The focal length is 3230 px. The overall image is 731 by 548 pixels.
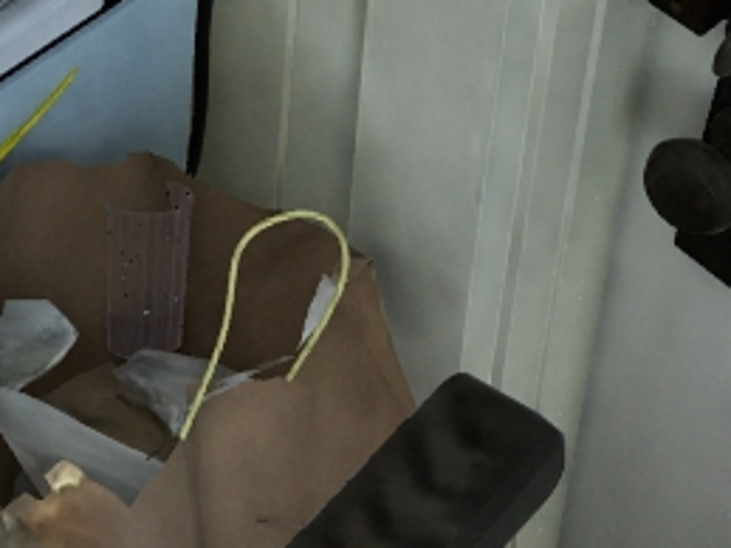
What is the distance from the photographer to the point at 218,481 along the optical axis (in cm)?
151.4

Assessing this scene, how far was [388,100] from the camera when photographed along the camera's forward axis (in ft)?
5.55

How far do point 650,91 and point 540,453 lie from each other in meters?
0.93

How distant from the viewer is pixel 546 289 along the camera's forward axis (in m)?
1.81

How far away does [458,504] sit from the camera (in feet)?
2.76

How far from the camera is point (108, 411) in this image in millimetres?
1672

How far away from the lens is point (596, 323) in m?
1.93

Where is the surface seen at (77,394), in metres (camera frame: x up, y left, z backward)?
(-0.062, 0.149, -1.669)

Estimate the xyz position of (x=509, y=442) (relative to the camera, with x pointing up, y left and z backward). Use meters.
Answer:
(-0.044, -0.038, -0.855)

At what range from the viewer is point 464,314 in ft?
5.79

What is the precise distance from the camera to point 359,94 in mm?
1708

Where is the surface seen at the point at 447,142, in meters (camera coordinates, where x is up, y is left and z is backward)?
(0.068, -0.042, -1.678)

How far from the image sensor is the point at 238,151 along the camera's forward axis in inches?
73.49

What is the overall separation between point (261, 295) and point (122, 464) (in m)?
0.16
